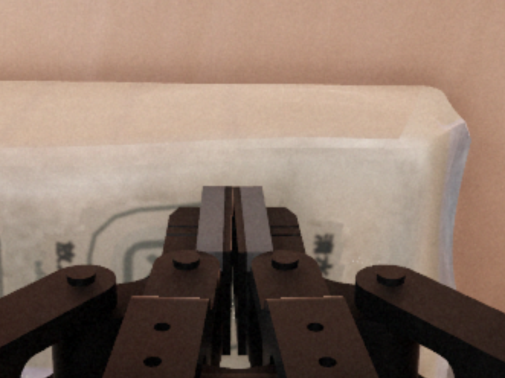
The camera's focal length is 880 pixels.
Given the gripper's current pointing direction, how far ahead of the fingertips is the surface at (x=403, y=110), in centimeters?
About 4.2 centimetres.
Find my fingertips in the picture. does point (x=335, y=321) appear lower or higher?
Lower.
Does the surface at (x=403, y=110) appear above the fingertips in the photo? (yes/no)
Yes.
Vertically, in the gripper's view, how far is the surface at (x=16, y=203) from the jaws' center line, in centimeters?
0.5 centimetres up.
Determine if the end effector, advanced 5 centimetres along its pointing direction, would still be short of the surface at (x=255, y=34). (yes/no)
Yes.
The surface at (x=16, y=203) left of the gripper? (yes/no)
Yes.
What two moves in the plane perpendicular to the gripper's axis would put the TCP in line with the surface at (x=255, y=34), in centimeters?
0.8 centimetres right and 2.8 centimetres up.
